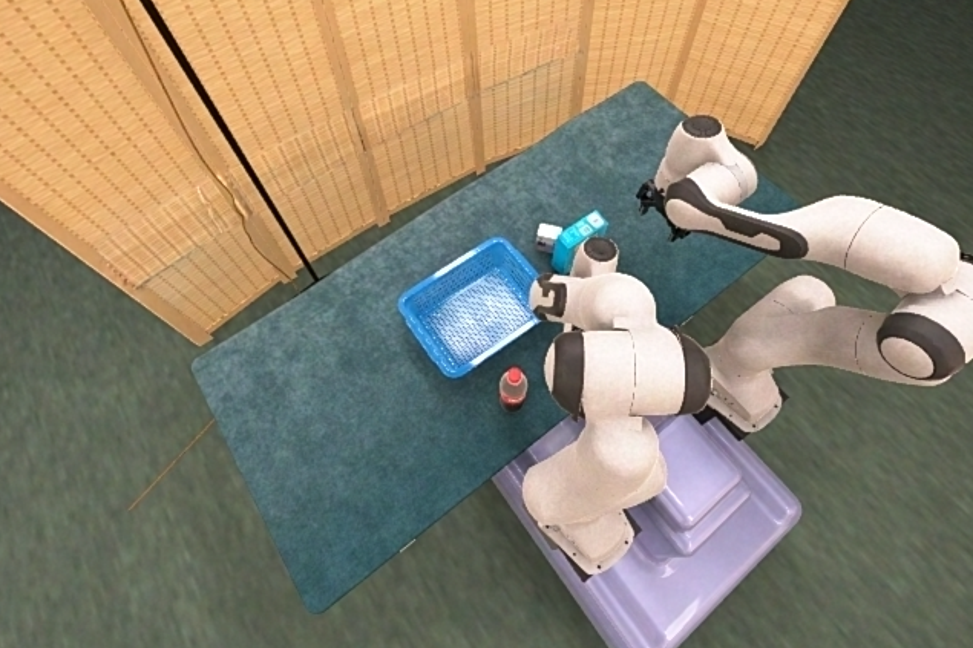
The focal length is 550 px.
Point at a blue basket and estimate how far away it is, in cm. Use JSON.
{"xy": [428, 334], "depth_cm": 146.3}
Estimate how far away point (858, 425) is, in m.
2.043
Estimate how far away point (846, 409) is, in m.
2.071
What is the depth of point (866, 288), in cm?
232.1
